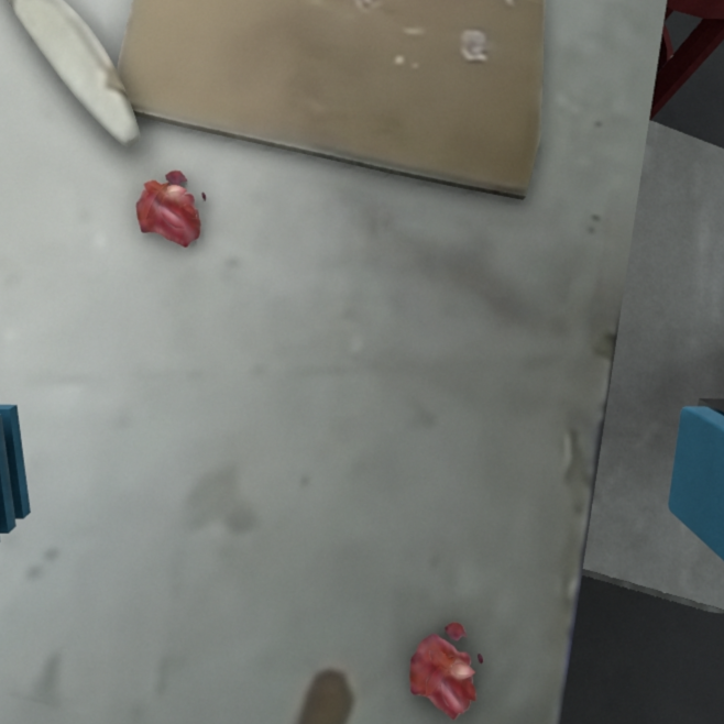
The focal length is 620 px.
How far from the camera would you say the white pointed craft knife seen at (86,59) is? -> 19 centimeters.
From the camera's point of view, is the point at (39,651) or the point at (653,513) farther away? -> The point at (653,513).
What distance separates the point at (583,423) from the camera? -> 22 centimeters.
